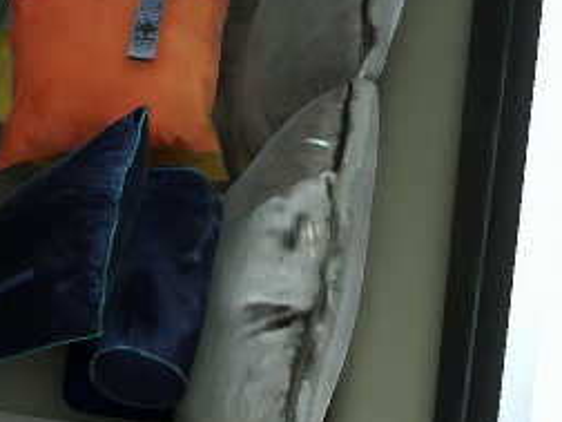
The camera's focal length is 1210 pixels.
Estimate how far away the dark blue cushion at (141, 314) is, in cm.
204.3
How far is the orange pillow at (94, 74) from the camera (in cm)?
225.6
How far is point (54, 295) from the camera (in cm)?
187.7
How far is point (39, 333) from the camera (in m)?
1.93
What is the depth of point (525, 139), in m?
2.40
